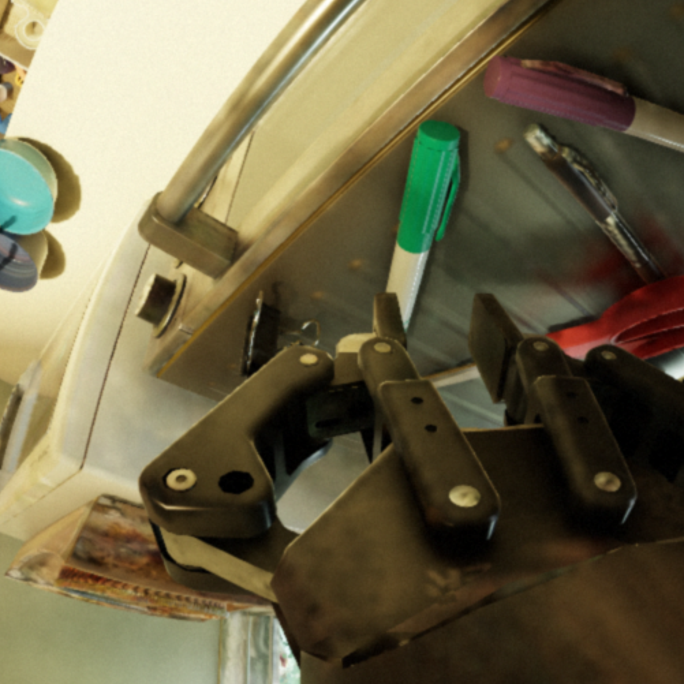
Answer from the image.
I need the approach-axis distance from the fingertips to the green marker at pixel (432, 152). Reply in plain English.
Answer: 0.6 inches more.
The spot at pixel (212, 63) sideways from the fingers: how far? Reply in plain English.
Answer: Best guess: 5.6 inches to the left.
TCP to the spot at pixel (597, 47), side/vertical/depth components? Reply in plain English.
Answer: The spot at pixel (597, 47) is 2.2 inches to the right, 3.8 inches up and 0.3 inches forward.
